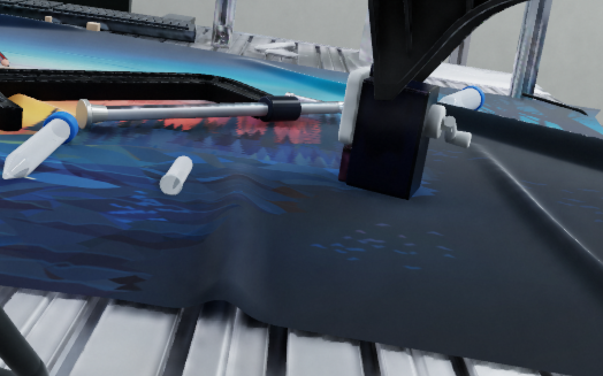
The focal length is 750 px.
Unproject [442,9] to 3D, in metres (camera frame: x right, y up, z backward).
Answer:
(0.088, 0.112, -0.465)

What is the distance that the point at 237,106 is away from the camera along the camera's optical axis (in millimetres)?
667

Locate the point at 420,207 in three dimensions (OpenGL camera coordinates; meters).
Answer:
(0.083, -0.014, -0.522)

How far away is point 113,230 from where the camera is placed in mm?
404

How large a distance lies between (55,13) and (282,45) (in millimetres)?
339

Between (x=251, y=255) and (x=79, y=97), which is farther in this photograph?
(x=79, y=97)

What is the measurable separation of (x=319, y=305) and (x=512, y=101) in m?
0.778

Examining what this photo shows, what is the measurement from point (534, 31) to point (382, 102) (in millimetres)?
646

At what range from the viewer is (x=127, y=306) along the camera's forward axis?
1.090 ft

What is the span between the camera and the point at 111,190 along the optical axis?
46.3 cm

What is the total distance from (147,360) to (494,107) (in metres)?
0.775

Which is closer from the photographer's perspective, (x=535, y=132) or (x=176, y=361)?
(x=176, y=361)

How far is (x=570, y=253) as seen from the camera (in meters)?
0.461

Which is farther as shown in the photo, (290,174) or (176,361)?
(290,174)

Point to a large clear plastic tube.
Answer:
[456, 99]

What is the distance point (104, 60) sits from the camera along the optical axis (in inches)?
34.71

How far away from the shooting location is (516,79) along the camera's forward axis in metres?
1.089

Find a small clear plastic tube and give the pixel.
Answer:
[182, 167]

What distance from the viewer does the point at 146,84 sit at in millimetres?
706
